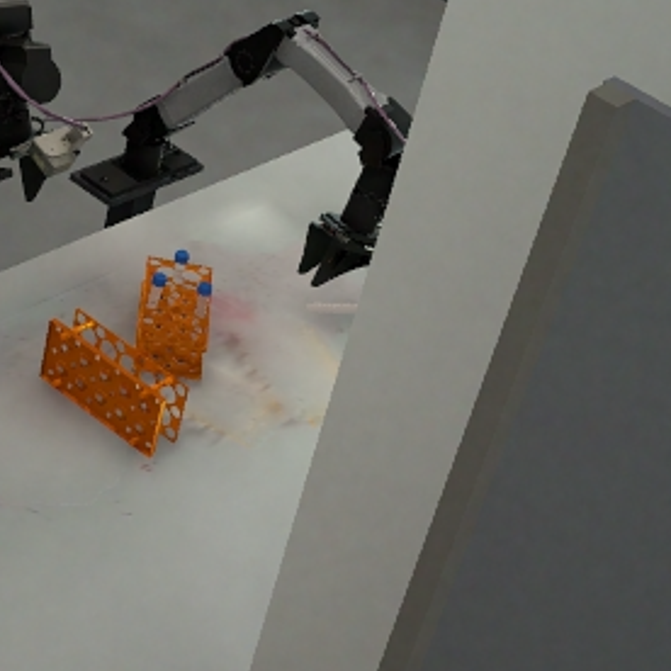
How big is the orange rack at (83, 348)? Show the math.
Actual size ≈ 22.7 cm
Edges: (49, 333), (177, 429)
Size in the image = √((177 − 49)² + (429 − 333)²) = 160 px
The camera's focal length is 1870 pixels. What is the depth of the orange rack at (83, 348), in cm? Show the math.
Depth = focal length × actual size / size in the image = 1870 × 22.7 / 160 = 265.3 cm
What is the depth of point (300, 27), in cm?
279.8
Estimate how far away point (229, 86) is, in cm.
290.1
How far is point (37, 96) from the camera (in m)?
2.272
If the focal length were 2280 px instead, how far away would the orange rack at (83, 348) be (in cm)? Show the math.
Depth = focal length × actual size / size in the image = 2280 × 22.7 / 160 = 323.5 cm
